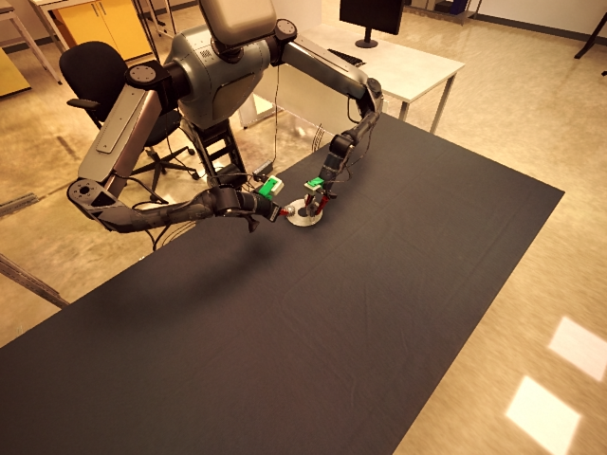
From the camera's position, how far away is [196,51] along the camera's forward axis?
0.779 m

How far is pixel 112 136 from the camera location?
652 millimetres

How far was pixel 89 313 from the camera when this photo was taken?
2.782 feet

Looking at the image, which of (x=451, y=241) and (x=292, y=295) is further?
(x=451, y=241)

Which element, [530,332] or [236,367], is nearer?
[236,367]

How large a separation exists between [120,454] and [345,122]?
6.720 feet

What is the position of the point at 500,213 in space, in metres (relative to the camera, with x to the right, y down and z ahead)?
(0.718, -0.050, 1.037)

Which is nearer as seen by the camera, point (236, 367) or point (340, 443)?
point (340, 443)

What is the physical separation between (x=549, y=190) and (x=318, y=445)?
1.214 m

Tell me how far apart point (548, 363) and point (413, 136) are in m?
1.422

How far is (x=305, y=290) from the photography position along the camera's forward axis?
2.856 ft

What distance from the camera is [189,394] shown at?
0.703m

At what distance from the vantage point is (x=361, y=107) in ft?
3.430

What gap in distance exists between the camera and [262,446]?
0.634m

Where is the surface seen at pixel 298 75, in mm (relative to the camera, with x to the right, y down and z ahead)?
(-39, -1138, 2125)

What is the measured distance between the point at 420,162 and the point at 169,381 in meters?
1.200

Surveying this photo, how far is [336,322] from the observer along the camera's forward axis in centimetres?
80.4
